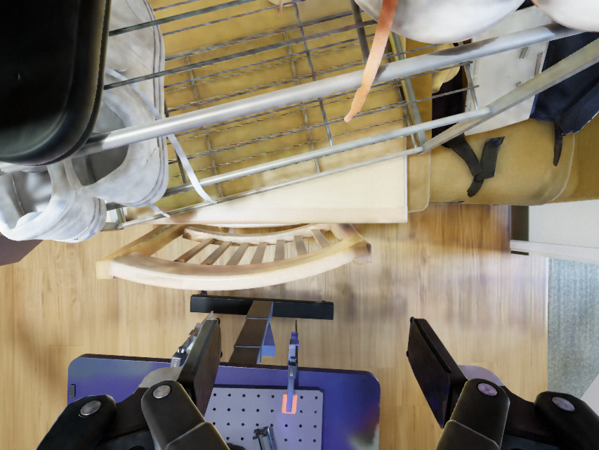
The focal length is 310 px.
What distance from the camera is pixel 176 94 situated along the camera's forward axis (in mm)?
596

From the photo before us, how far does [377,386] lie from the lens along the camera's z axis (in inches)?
21.96

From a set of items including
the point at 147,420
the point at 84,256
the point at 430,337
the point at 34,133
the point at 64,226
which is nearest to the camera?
the point at 147,420

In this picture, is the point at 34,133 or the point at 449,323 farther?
the point at 449,323

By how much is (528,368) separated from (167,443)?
1.78 meters

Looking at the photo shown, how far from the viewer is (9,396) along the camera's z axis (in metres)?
1.32

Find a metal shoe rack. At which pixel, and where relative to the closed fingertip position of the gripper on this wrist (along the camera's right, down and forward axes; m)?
(434, 62), offset (0.076, -0.147, 0.037)

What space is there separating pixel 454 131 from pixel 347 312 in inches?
40.88

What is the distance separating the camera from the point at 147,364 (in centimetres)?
54.6

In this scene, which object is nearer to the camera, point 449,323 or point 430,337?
point 430,337

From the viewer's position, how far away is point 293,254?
1.36 meters

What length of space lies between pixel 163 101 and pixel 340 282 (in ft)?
3.69

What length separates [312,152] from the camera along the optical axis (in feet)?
1.25

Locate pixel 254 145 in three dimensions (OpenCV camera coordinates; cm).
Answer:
(-8.9, -15.5, 60.1)

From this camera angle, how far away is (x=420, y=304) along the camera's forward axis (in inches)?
54.07

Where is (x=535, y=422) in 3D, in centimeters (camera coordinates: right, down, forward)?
(6.8, 5.7, 9.0)

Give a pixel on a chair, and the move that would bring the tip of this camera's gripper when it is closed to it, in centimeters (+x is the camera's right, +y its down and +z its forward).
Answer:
[202,275], offset (-16.6, 3.4, 34.8)

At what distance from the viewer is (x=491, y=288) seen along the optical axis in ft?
4.53

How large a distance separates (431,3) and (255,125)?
486 mm
